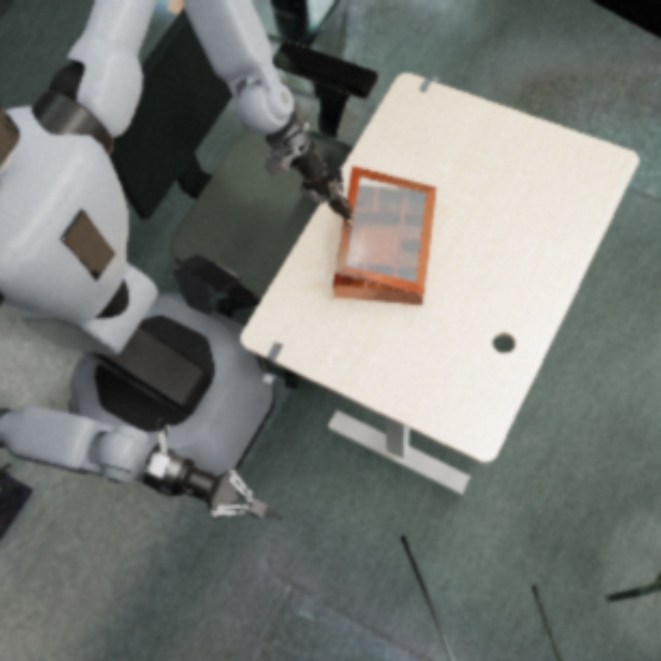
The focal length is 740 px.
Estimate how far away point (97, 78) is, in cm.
116.2
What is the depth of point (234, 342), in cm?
206.3
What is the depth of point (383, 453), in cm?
216.9
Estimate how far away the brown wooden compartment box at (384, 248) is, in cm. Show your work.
Actual size ≈ 27.7 cm
Endpoints: (376, 299), (396, 175)
Apparent size = √((396 − 376)² + (299 − 175)²) = 126 px
Distance from the camera = focal length × actual size ÷ apparent size = 740 × 27.7 ÷ 126 = 162.7 cm
